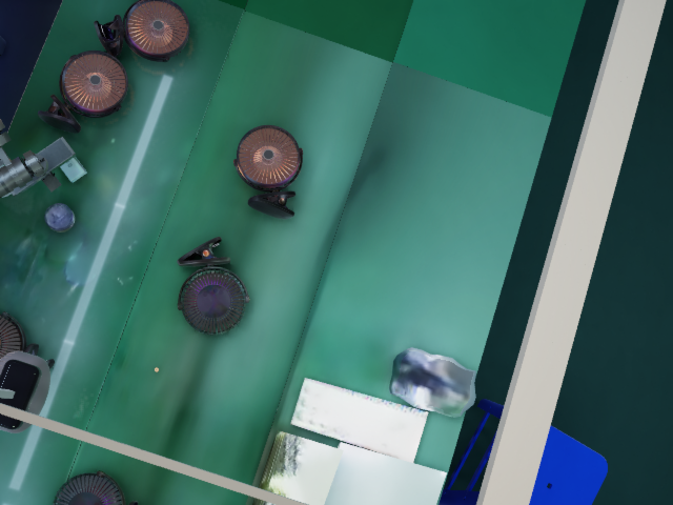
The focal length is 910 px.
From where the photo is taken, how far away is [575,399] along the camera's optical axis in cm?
288.6

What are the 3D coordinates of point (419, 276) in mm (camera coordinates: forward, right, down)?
(2155, 196, 56)

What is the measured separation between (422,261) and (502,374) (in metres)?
0.863

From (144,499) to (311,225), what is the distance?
726 mm

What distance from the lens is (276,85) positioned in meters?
2.208

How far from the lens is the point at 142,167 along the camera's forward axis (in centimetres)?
213.3

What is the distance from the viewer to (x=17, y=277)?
2.061 m

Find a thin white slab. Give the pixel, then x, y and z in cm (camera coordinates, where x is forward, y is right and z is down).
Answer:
[383, 427], at (207.6, 10.7, 40.0)

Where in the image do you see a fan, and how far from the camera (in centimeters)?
(258, 166), 211.4 centimeters

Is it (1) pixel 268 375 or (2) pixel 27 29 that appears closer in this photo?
(1) pixel 268 375

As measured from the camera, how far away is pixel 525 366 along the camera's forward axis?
4.054 ft

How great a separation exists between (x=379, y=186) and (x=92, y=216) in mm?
677

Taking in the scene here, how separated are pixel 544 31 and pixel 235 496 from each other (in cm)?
136.2

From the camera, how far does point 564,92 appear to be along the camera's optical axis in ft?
10.053

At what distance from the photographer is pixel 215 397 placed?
2.065 meters

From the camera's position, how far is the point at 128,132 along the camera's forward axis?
2145mm

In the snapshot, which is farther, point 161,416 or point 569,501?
point 569,501

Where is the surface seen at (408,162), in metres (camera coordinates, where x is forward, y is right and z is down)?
(2.201, 0.174, -0.218)

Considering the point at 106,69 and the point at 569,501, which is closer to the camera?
the point at 106,69
